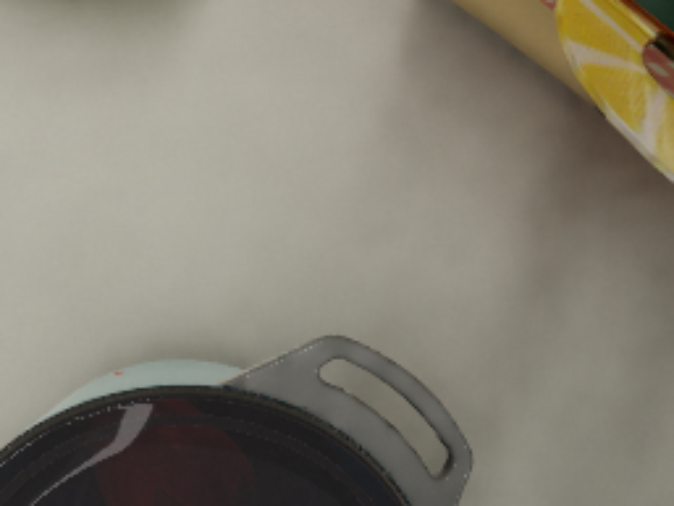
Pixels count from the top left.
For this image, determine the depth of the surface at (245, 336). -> 9.6 inches.
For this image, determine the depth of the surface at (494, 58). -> 10.3 inches.
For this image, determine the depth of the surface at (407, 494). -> 6.8 inches.
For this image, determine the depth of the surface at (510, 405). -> 10.2 inches.
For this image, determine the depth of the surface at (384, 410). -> 9.9 inches.
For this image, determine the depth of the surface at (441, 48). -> 10.1 inches.
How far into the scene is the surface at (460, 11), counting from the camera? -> 10.2 inches.
